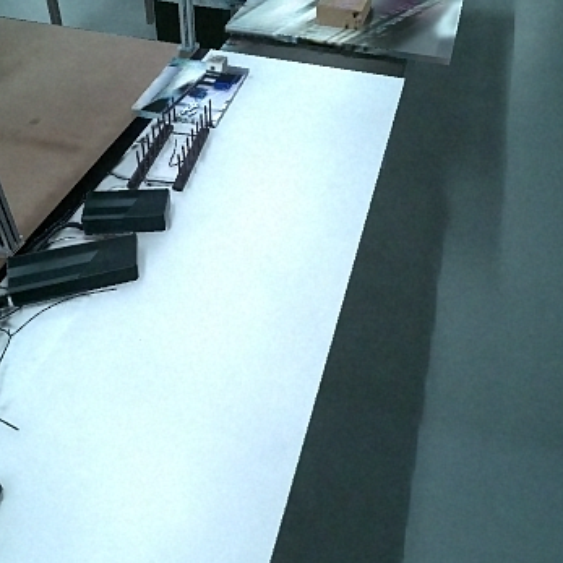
**What length does the power supply at (114, 255) have?**
Roughly 0.29 m at its longest.

**camera to the black rack distance pls**
Depth: 1.66 m.

**Range to the power supply at (114, 255)?**
The power supply at (114, 255) sits about 1.40 m away.

